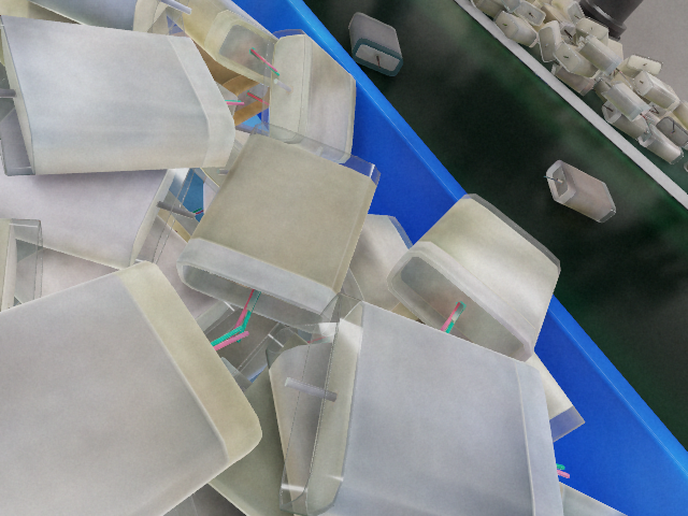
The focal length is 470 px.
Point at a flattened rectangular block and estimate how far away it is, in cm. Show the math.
Position in the image: (577, 185)
Opposite edges: (546, 174), (615, 209)
Apparent size = √((615 − 546)² + (209 − 174)²) = 77 px
True size ≈ 6.2 cm
Distance = focal length × true size ÷ apparent size = 470 × 6.2 ÷ 77 = 37.8 cm
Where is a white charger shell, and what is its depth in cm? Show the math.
Position in the image: (447, 281)
Opposite edges: (423, 235), (540, 329)
Apparent size = √((540 − 423)² + (329 − 235)²) = 150 px
True size ≈ 3.9 cm
Distance = focal length × true size ÷ apparent size = 470 × 3.9 ÷ 150 = 12.2 cm
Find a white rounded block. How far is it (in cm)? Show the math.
Position in the image: (570, 54)
Opposite edges: (557, 45), (591, 78)
Apparent size = √((591 − 557)² + (78 − 45)²) = 47 px
True size ≈ 5.9 cm
Distance = focal length × true size ÷ apparent size = 470 × 5.9 ÷ 47 = 59.0 cm
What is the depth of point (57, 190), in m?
0.108
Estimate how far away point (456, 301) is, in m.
0.127
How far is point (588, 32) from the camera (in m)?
0.614
